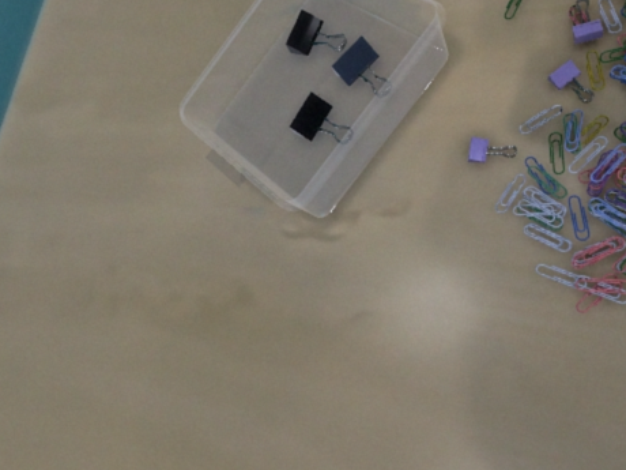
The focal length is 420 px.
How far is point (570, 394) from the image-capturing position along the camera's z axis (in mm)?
219

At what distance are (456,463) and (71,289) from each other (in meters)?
0.371

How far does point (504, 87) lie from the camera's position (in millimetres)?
281

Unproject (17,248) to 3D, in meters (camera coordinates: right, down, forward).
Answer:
(-0.303, 0.016, 0.479)

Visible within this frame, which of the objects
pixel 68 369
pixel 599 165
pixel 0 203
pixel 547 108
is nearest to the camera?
pixel 599 165

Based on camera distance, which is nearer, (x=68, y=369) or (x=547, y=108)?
(x=547, y=108)

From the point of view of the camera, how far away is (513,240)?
0.253 meters

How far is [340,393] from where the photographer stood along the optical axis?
0.921 ft

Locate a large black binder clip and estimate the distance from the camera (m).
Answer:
(304, 29), 0.359 m

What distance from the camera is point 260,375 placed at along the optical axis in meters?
0.312

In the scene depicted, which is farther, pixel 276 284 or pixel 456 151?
pixel 276 284

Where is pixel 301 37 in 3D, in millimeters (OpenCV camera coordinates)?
(-8, -161, 358)

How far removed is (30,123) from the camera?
525mm

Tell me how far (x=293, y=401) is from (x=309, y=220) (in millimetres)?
131

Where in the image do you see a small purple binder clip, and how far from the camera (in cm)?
[475, 150], 27.4 cm

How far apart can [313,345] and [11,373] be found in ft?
1.050

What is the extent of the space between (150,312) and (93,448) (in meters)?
0.119

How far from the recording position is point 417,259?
279mm

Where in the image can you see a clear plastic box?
[310, 176]

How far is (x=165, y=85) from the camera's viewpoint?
1.438ft
